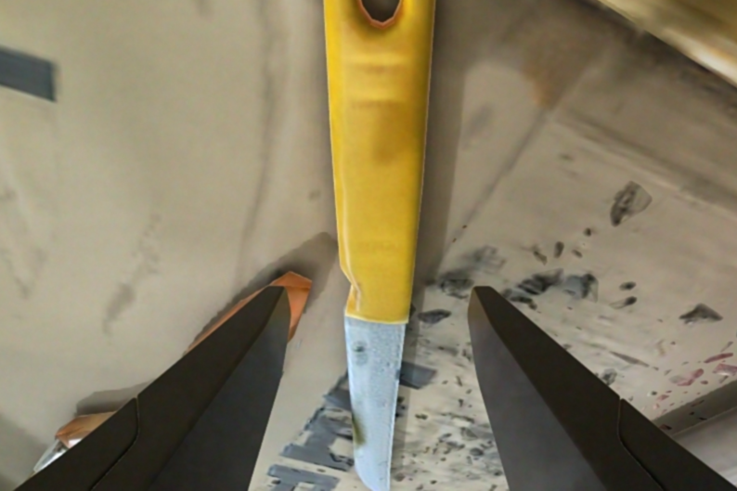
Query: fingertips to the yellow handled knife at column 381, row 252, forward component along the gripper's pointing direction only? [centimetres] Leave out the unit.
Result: 2.3
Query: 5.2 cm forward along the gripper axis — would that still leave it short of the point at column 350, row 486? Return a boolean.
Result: false
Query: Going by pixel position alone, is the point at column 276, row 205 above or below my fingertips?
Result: above
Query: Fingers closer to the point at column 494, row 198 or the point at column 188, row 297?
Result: point at column 494, row 198
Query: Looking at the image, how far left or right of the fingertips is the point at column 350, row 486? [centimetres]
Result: left by 1.6
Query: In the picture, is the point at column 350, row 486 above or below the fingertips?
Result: below
